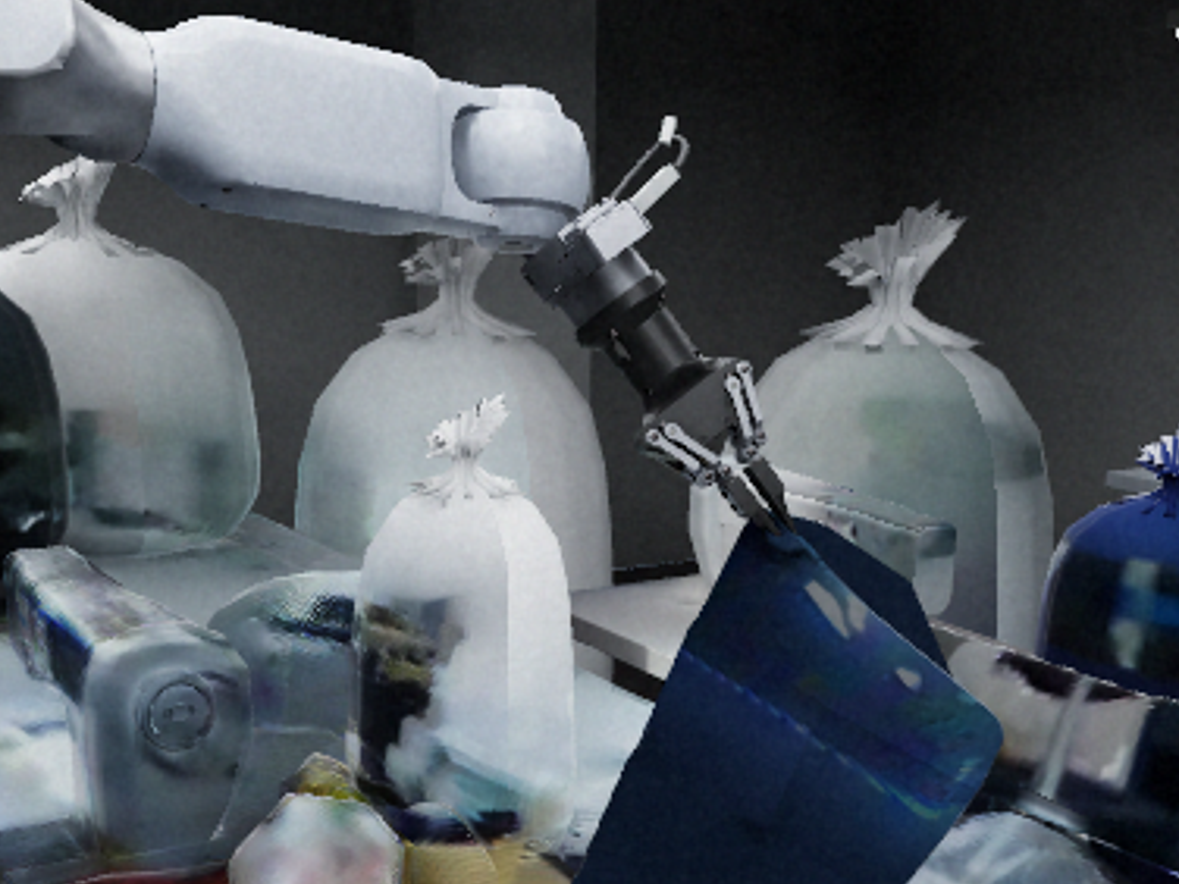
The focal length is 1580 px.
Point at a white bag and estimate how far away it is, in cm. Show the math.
Pixel: (446, 587)
Opposite edges: (355, 622), (569, 622)
Size in the image = 569 − 355 = 214 px
Actual size ≈ 22.1 cm
Distance = focal length × actual size ÷ size in the image = 1580 × 22.1 ÷ 214 = 163.2 cm
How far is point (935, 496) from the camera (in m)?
2.955
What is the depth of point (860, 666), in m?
1.039
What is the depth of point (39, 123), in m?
0.809
